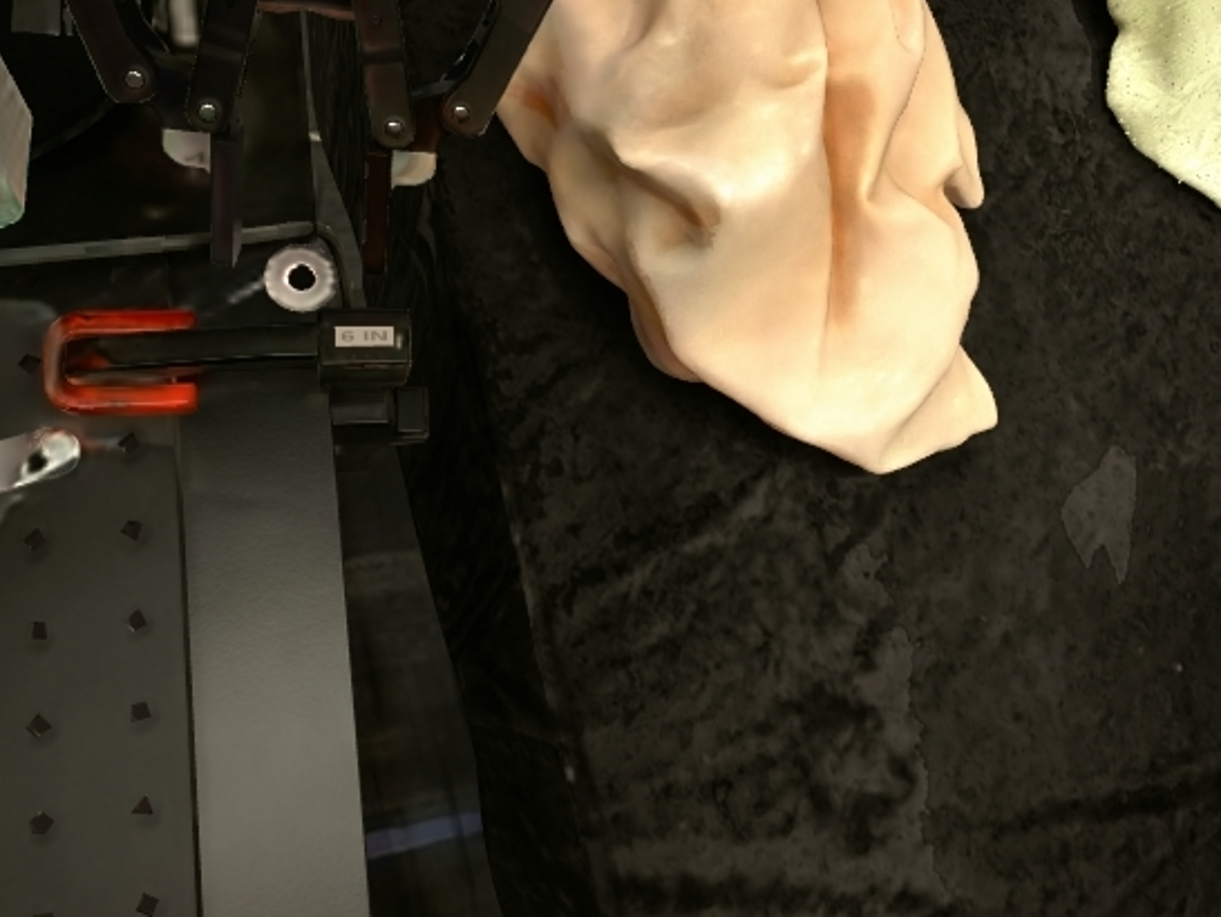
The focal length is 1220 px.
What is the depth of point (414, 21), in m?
0.45
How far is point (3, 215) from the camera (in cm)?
29.8
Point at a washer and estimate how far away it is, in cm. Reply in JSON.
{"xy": [280, 265], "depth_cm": 38.6}
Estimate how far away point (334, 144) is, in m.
0.69
